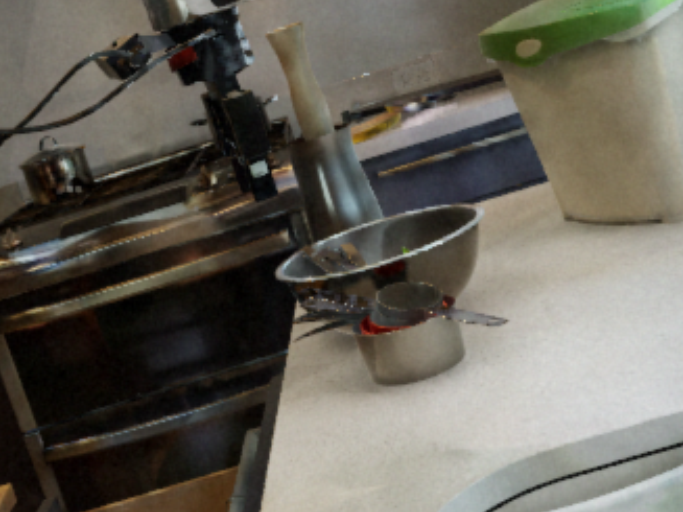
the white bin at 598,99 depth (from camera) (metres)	1.16
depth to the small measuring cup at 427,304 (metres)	0.99
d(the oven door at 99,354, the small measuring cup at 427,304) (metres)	1.78
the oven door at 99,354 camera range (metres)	2.66
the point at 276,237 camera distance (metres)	2.58
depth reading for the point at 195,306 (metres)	2.65
